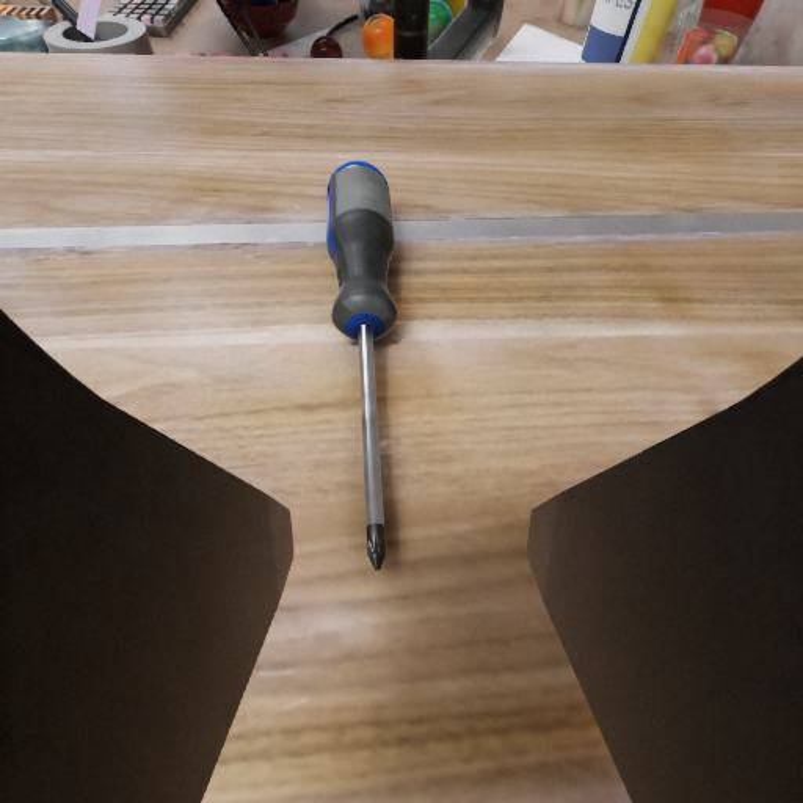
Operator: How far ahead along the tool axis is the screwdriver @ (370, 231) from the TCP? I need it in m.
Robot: 0.154 m
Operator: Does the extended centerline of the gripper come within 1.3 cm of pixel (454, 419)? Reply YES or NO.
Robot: NO
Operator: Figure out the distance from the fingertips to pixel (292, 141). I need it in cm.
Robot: 32.1 cm
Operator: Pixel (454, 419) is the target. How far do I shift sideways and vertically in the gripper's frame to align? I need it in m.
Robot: 0.020 m to the right and 0.017 m down
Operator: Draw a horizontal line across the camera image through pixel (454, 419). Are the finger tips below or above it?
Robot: Below
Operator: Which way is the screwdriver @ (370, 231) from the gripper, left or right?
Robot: Left
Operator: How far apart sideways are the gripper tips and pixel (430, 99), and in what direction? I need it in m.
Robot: 0.021 m to the right
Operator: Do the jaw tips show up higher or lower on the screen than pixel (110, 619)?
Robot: Higher
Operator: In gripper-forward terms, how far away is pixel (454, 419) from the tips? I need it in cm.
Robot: 9.8 cm
